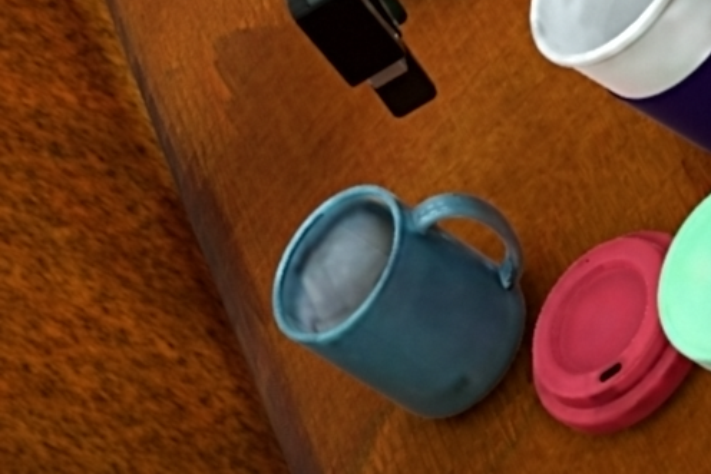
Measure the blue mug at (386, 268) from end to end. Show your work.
Physical span ≈ 11.3 cm
Edges: (306, 219), (517, 349)
Span in the image = sqrt((517 - 306)^2 + (349 - 219)^2) = 248 px
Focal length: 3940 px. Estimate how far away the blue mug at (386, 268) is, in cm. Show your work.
Distance = focal length * physical span / span in the image = 3940 * 11.3 / 248 = 179.5 cm
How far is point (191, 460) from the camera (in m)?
1.878
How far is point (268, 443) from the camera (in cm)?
193.8
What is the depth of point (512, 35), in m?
1.916
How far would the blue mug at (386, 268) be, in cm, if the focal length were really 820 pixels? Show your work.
Distance = focal length * physical span / span in the image = 820 * 11.3 / 248 = 37.4 cm
